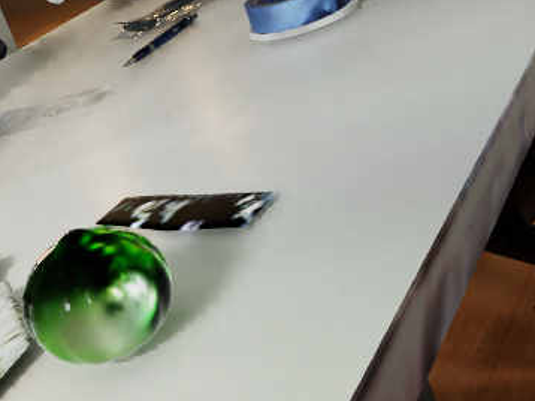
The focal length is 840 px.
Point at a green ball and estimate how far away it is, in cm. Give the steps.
Location: (99, 294)
Edges: (22, 295), (171, 295)
Apparent size = 171 - 22 = 149 px
Actual size ≈ 6.2 cm
Distance from the camera = focal length * actual size / apparent size = 840 * 6.2 / 149 = 35.0 cm
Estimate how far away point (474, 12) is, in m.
0.620
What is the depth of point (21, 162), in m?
0.672
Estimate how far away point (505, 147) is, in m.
0.440
